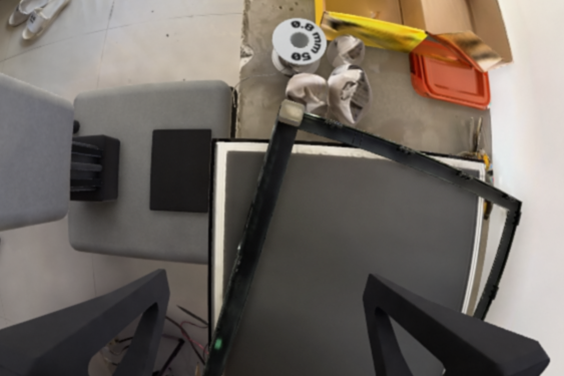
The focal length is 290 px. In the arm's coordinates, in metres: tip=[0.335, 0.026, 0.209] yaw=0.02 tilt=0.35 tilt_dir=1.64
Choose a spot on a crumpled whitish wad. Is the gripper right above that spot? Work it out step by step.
Crumpled whitish wad: at (353, 83)
Going straight down, the gripper lands at: (267, 231)
Error right in the picture: about 0.080 m
Error up in the picture: about 0.142 m
Picture right, in the arm's axes = (cos(yaw), sin(yaw)) = (cos(0.02), sin(0.02)) = (1.000, 0.020)
Picture up, in the arm's axes = (-sin(yaw), cos(yaw)) = (-0.020, 1.000)
Move = error right * picture right + error up * picture up = 0.080 * (1.000, 0.020) + 0.142 * (-0.020, 1.000) = (0.077, 0.144) m
Goal = tip + move = (0.335, 0.026) + (0.077, 0.144) = (0.412, 0.170) m
Length of the move = sqrt(0.077^2 + 0.144^2) = 0.163 m
Lined up (within 0.02 m)? 0.163 >= 0.02, so no
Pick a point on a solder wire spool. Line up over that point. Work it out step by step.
Solder wire spool: at (293, 57)
Going straight down, the gripper lands at: (267, 231)
Error right in the picture: about 0.021 m
Error up in the picture: about 0.167 m
Picture right, in the arm's axes = (cos(yaw), sin(yaw)) = (cos(0.02), sin(0.02)) = (1.000, 0.020)
Picture up, in the arm's axes = (-sin(yaw), cos(yaw)) = (-0.020, 1.000)
Move = error right * picture right + error up * picture up = 0.021 * (1.000, 0.020) + 0.167 * (-0.020, 1.000) = (0.018, 0.167) m
Goal = tip + move = (0.335, 0.026) + (0.018, 0.167) = (0.353, 0.193) m
Length of the move = sqrt(0.018^2 + 0.167^2) = 0.168 m
Lined up before moving (within 0.02 m)? 0.168 >= 0.02, so no
